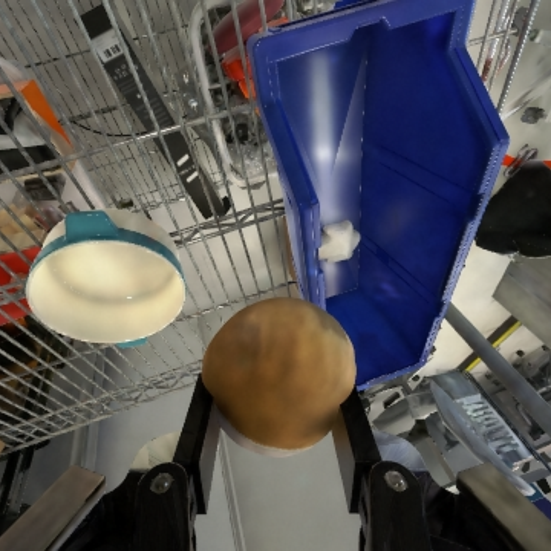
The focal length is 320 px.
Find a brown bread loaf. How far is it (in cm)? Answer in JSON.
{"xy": [274, 346], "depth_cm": 8.9}
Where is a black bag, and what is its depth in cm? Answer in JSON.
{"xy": [525, 211], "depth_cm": 138.6}
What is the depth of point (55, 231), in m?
0.26
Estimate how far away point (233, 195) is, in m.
1.11
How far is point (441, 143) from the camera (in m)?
0.23
